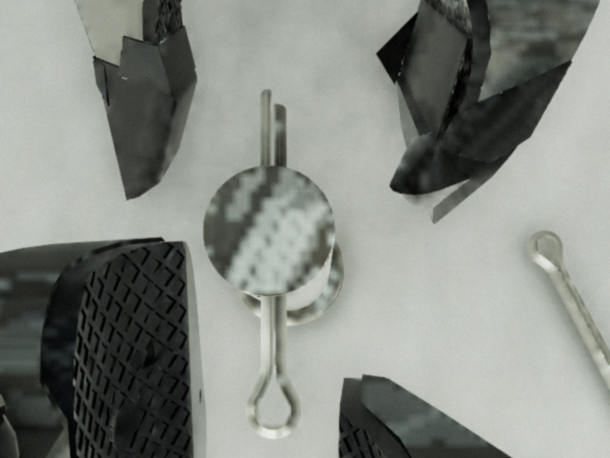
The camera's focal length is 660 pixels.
Query: Does the silver cotter pin @ <272, 346> lie beyond 2.8 inches of the camera?
Result: yes
Query: Estimate the distance that separates the silver cotter pin @ <272, 346> and the spot at pixel <491, 384>.
Result: around 3.1 inches
Query: What distance is there between the silver metal pin @ <263, 248> and the spot at pixel <419, 59>?
Result: around 2.2 inches
Query: If you measured straight from the spot at pixel <401, 393> to the spot at pixel <312, 407> with a ruler, what would you get?
Result: around 3.2 inches
Query: From this vantage point, how far off is the silver metal pin @ <263, 248>?
Result: around 3.9 inches
Query: Tell me the distance from the camera to the spot at pixel <491, 384>.
Result: around 6.2 inches
Query: By how much does the camera's distance to the spot at pixel <312, 407> exceed its distance to the spot at pixel <401, 393>?
Result: around 3.0 inches
Query: Tell me which of the spot at pixel <419, 59> and the spot at pixel <557, 432> is more distant from the lens.
Result: the spot at pixel <557, 432>
